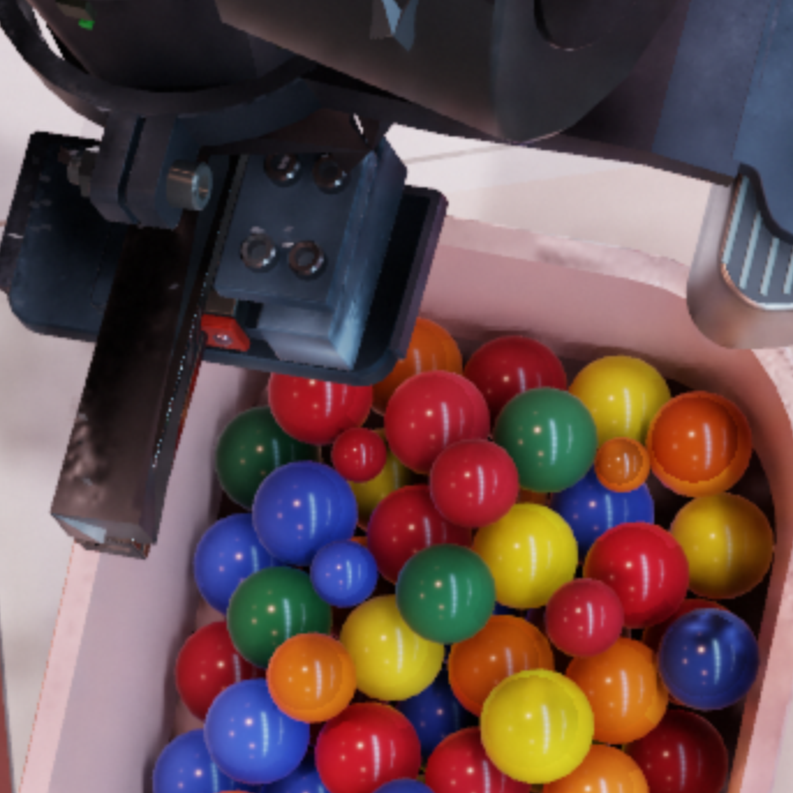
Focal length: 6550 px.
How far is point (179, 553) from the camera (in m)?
1.09
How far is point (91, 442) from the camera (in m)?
0.90
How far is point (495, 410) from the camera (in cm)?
107.9
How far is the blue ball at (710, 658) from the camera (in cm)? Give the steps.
Real size ≈ 1.6 cm
Edges: (657, 658), (760, 658)
Size in the image = 760 − 657 = 103 px
Distance from the camera = focal length × real size ÷ size in the image = 6550 × 1.6 ÷ 103 = 101.7 cm
